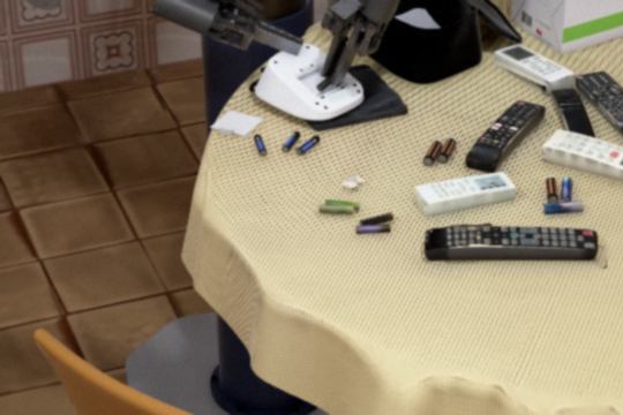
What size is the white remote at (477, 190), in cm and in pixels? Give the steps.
Actual span ~ 12.7 cm
Endpoints: (416, 202), (514, 184)
Span in the image = sqrt((514 - 416)**2 + (202 - 184)**2) = 100 px
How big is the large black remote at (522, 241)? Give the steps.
Actual span ~ 21.0 cm
Endpoints: (424, 242), (597, 241)
Span in the image = sqrt((597 - 424)**2 + (242 - 241)**2) = 173 px
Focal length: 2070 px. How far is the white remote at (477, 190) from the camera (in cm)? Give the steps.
Distance = focal length * actual span / span in the image = 2070 * 12.7 / 100 = 262.9 cm
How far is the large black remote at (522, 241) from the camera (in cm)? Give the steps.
Distance = focal length * actual span / span in the image = 2070 * 21.0 / 173 = 251.3 cm
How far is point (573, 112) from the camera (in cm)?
278.0
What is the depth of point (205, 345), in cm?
371.8
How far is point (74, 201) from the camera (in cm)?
420.2
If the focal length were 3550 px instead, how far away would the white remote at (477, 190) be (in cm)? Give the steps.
Distance = focal length * actual span / span in the image = 3550 * 12.7 / 100 = 450.9 cm
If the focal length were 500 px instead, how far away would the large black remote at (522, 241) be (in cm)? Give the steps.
Distance = focal length * actual span / span in the image = 500 * 21.0 / 173 = 60.7 cm
